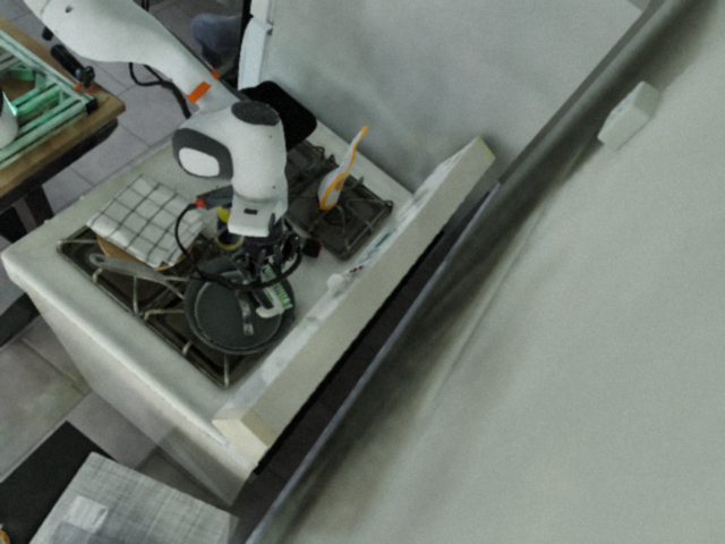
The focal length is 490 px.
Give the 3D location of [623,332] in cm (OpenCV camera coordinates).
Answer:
(21.0, 4.9, 39.6)

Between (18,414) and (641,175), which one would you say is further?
(18,414)

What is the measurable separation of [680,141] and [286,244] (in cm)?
64.5

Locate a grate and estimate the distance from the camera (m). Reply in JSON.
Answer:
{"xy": [94, 277], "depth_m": 0.927}

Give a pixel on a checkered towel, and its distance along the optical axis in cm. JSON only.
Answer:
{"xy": [146, 223], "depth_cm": 97.5}

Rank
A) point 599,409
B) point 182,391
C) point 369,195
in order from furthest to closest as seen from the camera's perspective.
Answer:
point 369,195 → point 182,391 → point 599,409

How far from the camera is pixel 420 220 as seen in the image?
2.983ft

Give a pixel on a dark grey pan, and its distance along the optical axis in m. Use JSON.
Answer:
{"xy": [146, 273], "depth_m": 0.879}

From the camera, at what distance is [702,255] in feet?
1.21

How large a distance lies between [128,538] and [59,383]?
958 mm

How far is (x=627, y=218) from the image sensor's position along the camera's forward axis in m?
0.57

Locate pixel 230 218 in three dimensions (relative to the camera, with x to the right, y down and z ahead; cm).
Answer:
(-20.8, -8.5, 77.6)

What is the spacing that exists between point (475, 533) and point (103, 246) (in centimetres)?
84.2

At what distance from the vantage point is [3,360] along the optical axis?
1.64 meters

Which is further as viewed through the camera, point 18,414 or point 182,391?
point 18,414

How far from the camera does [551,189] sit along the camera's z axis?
3.830 feet

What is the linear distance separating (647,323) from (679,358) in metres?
0.07

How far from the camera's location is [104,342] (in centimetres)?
89.6

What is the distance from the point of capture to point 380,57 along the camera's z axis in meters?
1.11

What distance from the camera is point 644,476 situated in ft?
0.88
